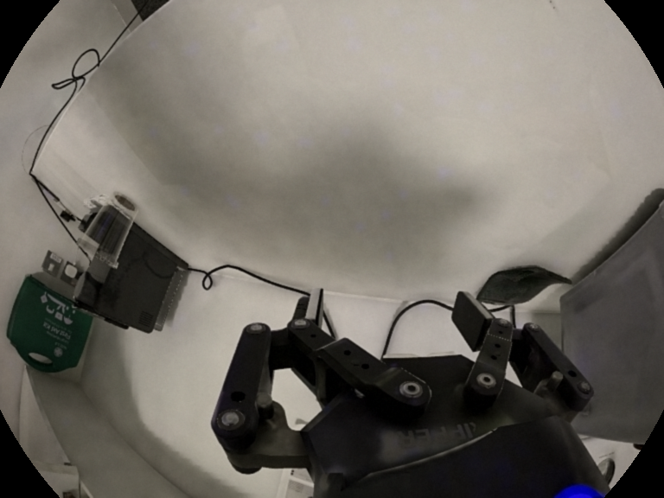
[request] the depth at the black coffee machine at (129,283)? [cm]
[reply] 48.2 cm.
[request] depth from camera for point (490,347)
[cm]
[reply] 7.9 cm.
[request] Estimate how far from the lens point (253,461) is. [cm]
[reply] 5.3 cm.
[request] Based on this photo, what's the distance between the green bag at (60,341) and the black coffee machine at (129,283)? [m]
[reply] 0.566 m.
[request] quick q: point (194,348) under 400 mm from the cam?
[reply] No.
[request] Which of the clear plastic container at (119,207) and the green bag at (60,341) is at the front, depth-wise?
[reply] The clear plastic container.
